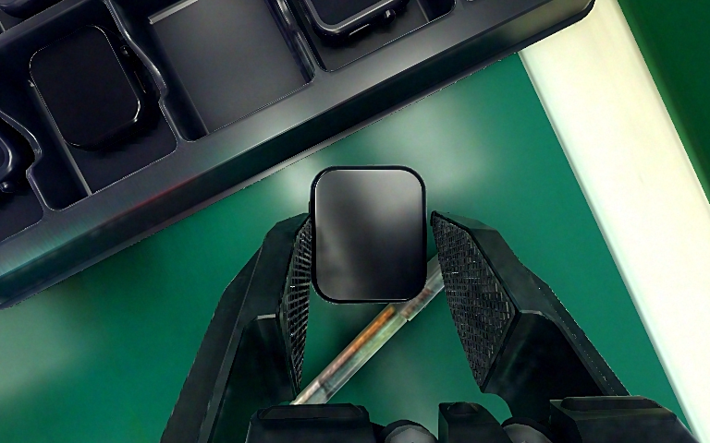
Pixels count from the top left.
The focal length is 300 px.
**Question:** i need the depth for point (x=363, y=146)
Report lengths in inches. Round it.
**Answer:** 6 in.

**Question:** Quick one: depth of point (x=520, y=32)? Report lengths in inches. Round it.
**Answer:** 5 in.

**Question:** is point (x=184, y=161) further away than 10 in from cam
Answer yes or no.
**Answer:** No.

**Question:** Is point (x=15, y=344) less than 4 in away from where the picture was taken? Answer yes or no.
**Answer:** No.

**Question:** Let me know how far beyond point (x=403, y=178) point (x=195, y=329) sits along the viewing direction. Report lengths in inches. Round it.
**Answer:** 2 in.

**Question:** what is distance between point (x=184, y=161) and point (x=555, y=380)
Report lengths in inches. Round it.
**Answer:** 5 in.

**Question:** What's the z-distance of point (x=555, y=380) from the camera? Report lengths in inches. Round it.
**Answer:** 2 in.

